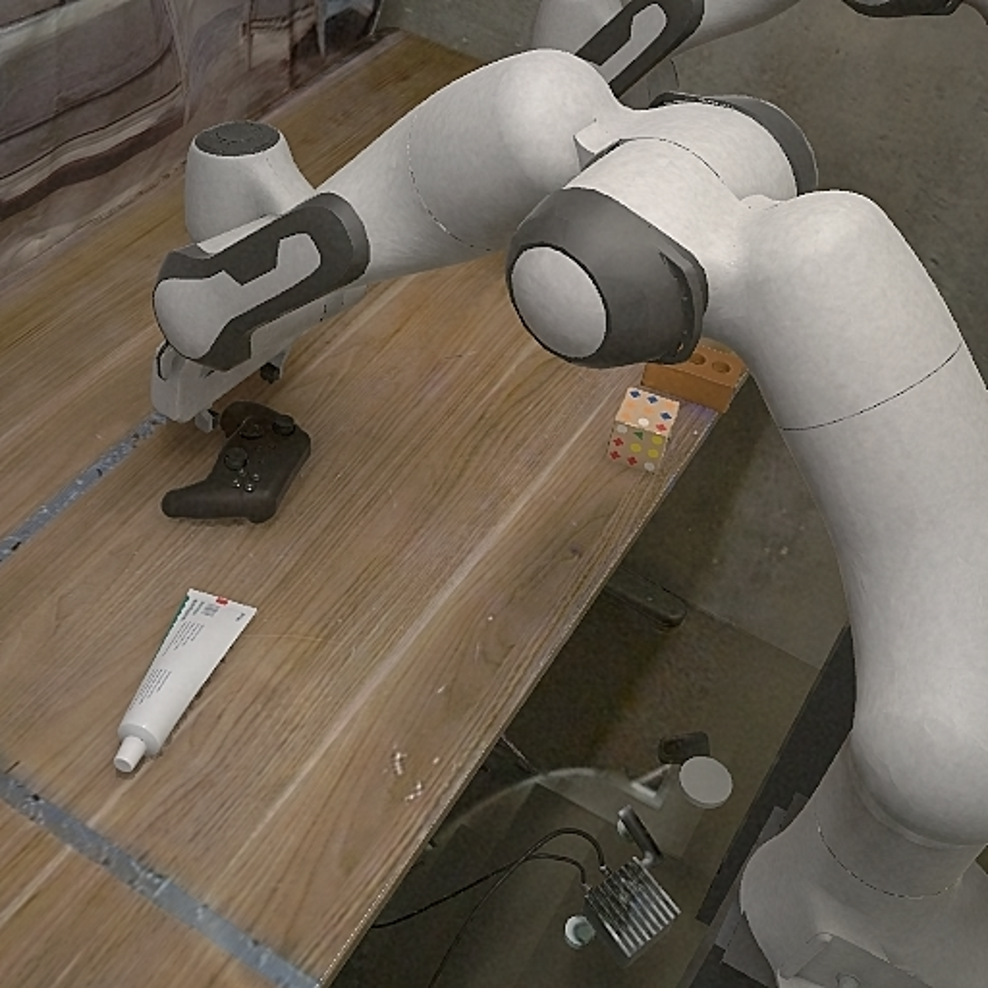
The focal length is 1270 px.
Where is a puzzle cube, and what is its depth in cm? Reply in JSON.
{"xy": [651, 433], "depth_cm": 127.6}
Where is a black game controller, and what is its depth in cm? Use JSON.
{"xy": [247, 454], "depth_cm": 119.6}
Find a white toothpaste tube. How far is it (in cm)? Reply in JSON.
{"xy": [180, 649], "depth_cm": 106.3}
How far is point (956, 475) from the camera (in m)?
0.670
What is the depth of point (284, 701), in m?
1.069
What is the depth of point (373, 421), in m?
1.317
